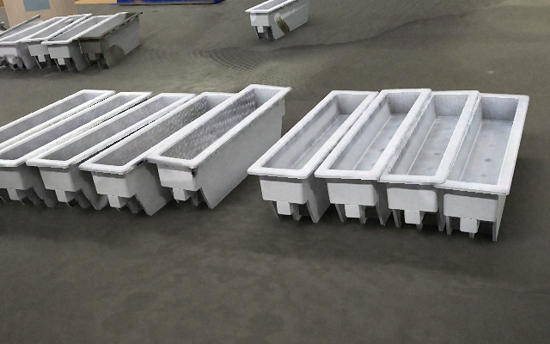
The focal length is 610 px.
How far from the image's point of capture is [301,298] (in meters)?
0.281

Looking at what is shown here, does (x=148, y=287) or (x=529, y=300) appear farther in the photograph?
(x=148, y=287)

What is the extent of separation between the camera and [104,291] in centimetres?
30.1

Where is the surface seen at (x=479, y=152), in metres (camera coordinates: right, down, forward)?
(0.118, -0.011, 0.354)

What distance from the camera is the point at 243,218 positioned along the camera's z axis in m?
0.355

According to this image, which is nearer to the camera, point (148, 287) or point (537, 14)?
point (148, 287)

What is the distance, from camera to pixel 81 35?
2.244 feet

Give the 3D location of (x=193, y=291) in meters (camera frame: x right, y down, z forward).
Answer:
(-0.039, 0.057, 0.294)

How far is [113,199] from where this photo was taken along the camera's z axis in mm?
351

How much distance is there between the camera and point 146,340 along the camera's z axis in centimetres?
26.5

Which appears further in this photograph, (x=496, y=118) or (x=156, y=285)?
(x=496, y=118)

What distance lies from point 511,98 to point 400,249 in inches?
5.62

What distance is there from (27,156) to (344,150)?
0.185 metres

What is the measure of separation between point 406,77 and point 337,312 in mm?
347

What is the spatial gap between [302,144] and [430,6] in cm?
56.5

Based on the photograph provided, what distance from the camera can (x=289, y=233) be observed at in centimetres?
33.5

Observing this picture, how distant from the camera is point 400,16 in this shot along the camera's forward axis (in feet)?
2.658
